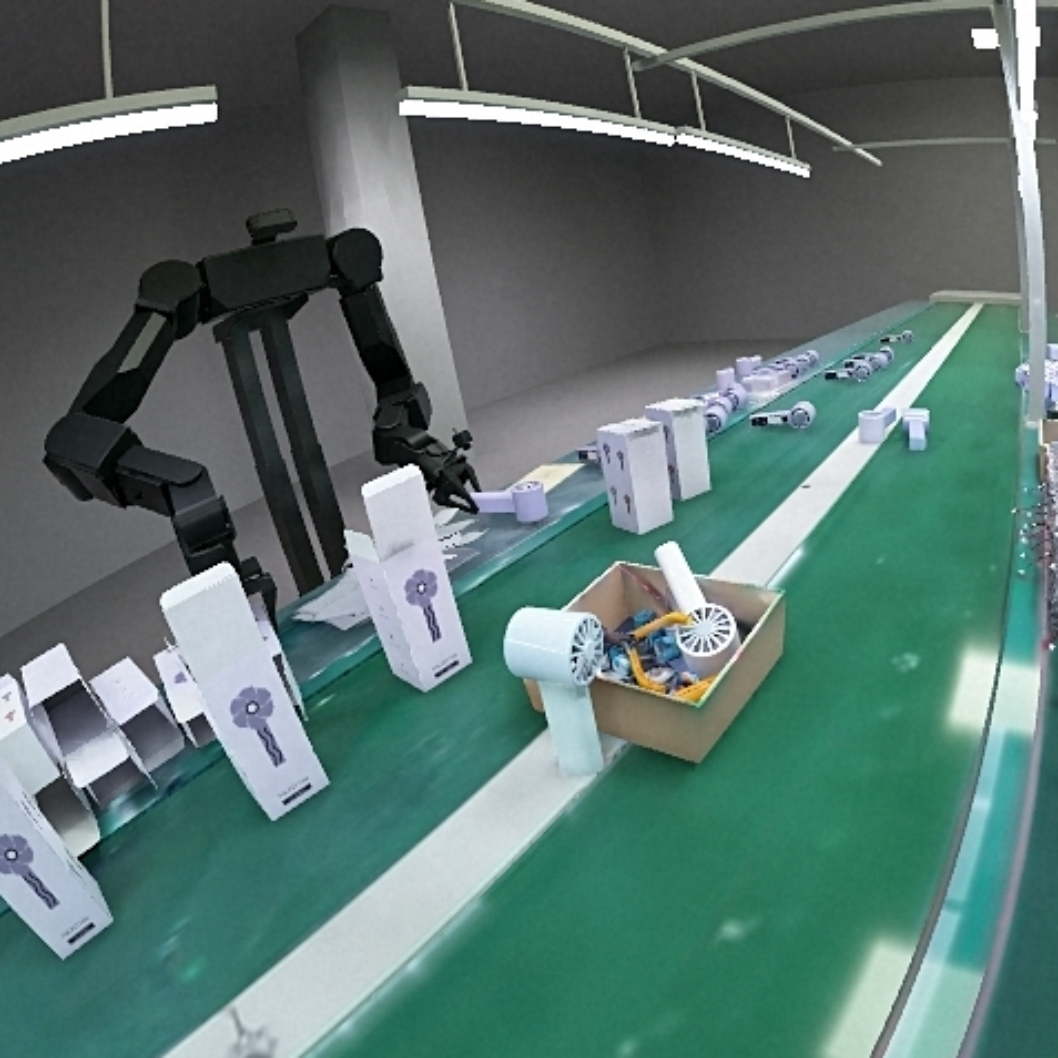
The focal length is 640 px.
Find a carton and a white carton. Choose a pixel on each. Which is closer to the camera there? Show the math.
Carton: pixel (256, 715), depth: about 49.8 cm
White carton: pixel (648, 480), depth: about 96.6 cm
Compare the depths: 49.8 < 96.6
Closer to the camera: carton
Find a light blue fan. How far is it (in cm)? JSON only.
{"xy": [562, 675], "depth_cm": 45.9}
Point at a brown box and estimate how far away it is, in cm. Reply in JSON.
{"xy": [677, 724], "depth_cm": 51.0}
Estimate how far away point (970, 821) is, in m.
0.396
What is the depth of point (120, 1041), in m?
0.296
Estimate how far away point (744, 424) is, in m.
1.496
